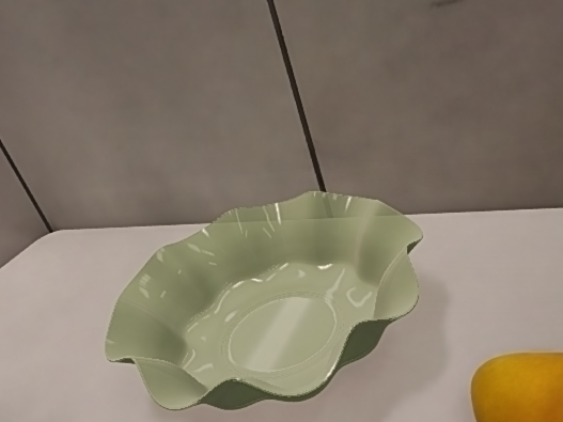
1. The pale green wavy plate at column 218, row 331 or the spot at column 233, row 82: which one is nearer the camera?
the pale green wavy plate at column 218, row 331
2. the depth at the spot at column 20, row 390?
42 centimeters
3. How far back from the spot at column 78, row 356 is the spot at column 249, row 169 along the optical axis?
9 centimeters
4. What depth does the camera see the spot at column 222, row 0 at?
45 centimeters
